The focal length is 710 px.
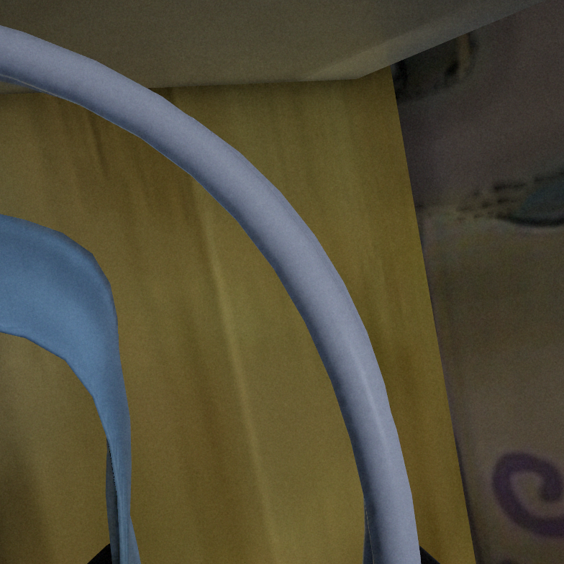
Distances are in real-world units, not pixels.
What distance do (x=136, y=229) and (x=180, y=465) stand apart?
0.098m

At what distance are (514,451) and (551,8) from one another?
0.747 feet

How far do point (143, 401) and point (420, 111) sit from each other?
237 millimetres

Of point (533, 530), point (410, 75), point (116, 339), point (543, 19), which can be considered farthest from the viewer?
point (410, 75)

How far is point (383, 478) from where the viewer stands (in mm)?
80

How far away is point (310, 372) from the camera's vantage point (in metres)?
0.336

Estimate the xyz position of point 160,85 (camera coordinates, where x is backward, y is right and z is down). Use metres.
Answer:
(-0.290, -0.049, -0.080)

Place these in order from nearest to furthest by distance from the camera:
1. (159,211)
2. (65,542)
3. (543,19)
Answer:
1. (65,542)
2. (159,211)
3. (543,19)

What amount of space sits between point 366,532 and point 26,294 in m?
0.059

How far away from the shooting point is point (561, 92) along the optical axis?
1.114 ft

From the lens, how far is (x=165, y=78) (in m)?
0.280

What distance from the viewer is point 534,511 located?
1.257 ft

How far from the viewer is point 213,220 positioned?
30.7 cm

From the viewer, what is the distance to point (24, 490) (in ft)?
0.817

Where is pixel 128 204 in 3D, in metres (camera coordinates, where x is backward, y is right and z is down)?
(-0.282, -0.061, -0.031)

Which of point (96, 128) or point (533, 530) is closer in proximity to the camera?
point (96, 128)

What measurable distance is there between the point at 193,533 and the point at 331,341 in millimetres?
235

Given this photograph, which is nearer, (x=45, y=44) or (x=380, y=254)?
(x=45, y=44)

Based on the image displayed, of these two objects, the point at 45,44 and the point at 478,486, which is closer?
the point at 45,44

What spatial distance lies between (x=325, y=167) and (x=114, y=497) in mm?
285

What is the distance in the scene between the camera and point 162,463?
0.284 metres

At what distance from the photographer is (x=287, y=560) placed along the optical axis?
0.321 meters

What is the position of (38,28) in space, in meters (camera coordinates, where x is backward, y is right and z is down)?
(-0.195, -0.066, -0.069)
